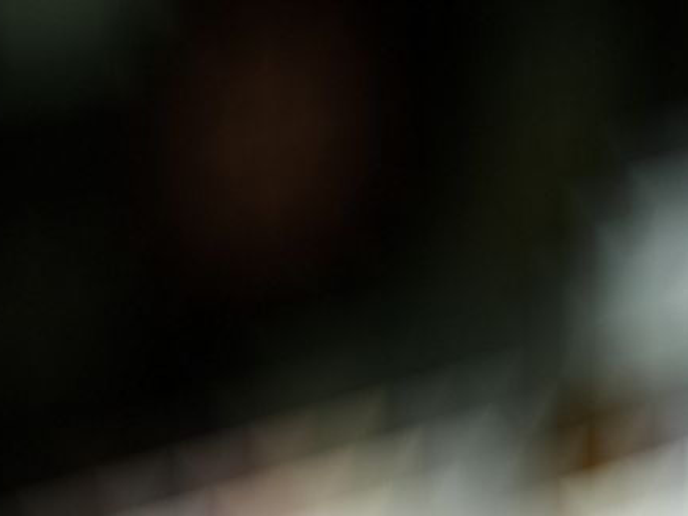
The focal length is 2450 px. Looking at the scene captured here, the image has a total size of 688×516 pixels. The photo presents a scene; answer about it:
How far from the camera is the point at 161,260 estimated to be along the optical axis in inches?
42.52

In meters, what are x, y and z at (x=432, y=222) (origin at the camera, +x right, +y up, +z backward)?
(0.041, 0.017, -1.145)

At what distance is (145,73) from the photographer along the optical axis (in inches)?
41.00

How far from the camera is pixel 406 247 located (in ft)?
3.750

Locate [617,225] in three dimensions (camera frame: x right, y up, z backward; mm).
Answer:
(134, 16, -1201)

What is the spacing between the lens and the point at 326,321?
44.73 inches

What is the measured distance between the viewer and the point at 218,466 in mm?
1137

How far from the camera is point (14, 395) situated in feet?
3.508

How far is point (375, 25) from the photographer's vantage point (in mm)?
1089

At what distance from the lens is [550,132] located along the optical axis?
1159 mm

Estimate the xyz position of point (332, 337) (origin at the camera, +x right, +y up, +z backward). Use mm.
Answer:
(-5, -37, -1141)

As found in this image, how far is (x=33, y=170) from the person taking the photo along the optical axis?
103.3 cm
